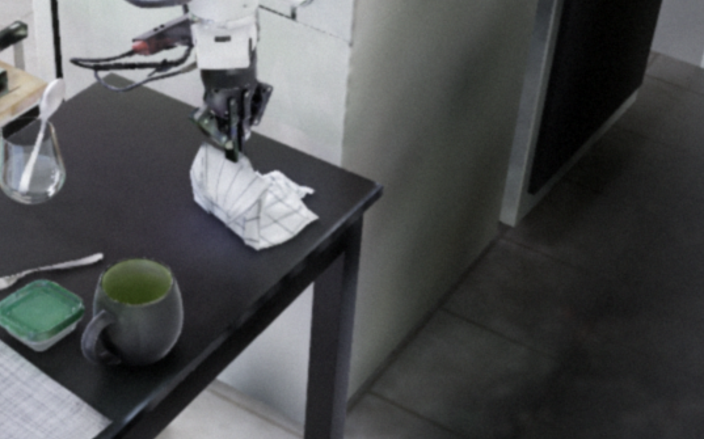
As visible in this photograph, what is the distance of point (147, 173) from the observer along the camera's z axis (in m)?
1.904

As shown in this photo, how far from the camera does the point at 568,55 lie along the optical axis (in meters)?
2.815

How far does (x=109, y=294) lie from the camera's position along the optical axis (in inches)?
63.28

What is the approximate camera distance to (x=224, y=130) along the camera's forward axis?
1.738 metres

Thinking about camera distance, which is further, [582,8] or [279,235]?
[582,8]

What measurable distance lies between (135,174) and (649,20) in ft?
5.828

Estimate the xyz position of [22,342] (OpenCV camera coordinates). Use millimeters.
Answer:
(-403, 151, 1615)

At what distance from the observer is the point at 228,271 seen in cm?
174.5

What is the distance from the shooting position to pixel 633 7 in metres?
3.090

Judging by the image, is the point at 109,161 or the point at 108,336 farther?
the point at 109,161

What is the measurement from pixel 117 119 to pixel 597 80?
1.434 m

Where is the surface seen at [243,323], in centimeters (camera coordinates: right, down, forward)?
(-14.4, 13.7, 172.9)

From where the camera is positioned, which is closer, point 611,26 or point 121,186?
point 121,186

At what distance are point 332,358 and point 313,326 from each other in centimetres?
6.1

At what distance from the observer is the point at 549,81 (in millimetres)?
2826

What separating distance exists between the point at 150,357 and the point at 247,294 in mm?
188

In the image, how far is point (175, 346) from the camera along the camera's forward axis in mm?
1627
